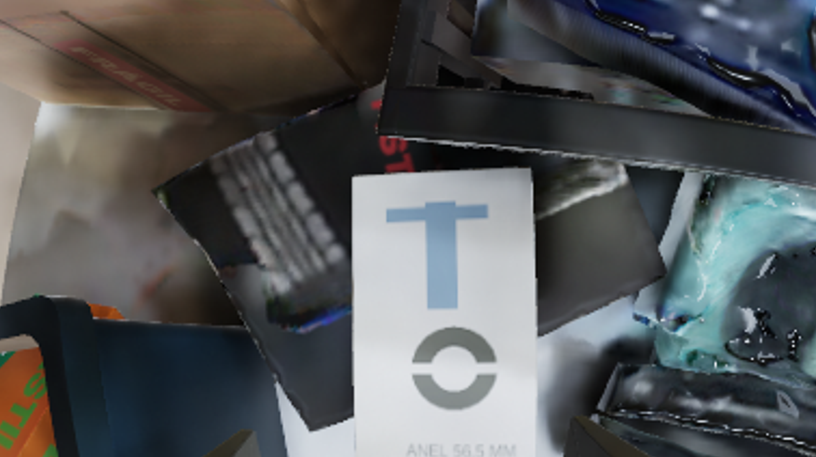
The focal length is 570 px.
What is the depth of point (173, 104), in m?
0.246
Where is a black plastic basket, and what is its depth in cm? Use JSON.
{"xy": [467, 113], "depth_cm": 11.5}
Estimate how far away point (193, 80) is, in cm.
20.6
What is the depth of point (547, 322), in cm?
16.8
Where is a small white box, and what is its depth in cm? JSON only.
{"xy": [441, 261], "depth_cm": 15.0}
